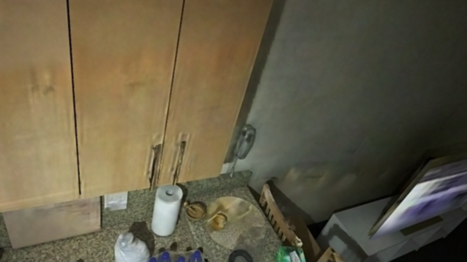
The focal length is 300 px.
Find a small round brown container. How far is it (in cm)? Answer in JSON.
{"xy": [193, 218], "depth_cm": 169.3}
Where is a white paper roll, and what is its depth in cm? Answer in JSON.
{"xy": [163, 207], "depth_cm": 155.4}
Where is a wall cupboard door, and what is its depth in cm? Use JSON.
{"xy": [217, 35], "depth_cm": 90.4}
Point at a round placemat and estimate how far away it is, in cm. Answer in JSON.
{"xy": [236, 222], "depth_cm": 174.1}
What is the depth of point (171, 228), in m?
1.68
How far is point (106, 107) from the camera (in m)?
0.89
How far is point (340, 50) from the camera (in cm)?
166.1
